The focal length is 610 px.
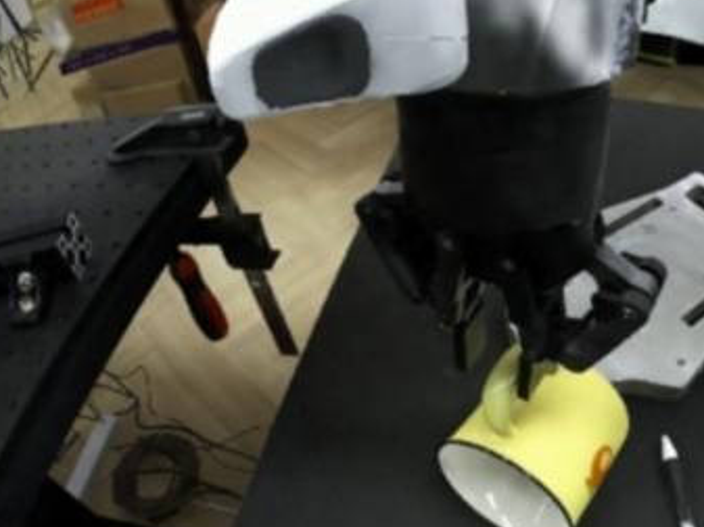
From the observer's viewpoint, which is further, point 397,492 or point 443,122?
point 397,492

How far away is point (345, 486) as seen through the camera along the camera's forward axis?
39.3 cm

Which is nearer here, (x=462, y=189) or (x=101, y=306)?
(x=462, y=189)

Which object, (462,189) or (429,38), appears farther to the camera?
(462,189)

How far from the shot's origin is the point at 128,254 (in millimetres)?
364

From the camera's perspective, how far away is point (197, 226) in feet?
1.529

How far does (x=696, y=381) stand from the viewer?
38.9cm

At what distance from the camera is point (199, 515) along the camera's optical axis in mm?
1183

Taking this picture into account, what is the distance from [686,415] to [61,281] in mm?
428

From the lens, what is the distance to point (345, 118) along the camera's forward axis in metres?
2.186

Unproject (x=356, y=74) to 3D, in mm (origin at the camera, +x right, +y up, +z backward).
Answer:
(0, 48, -149)

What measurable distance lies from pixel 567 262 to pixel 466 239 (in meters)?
0.040

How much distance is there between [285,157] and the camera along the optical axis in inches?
81.42

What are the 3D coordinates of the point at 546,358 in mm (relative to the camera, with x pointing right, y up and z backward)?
(87, -42, -260)

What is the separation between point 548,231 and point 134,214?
0.281m

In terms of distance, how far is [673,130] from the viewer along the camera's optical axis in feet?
2.008

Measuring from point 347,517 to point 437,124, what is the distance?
29.2 centimetres
